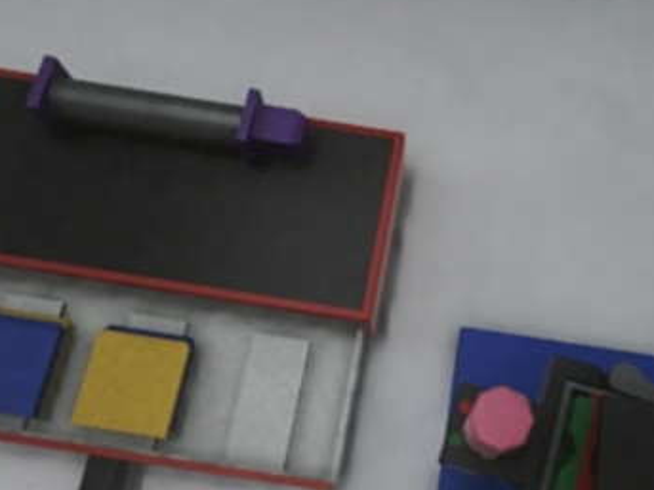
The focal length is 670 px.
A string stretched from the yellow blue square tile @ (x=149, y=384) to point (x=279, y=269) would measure 9 centimetres.
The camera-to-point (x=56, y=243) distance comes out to 37 centimetres.
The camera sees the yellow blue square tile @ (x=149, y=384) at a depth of 36 centimetres.
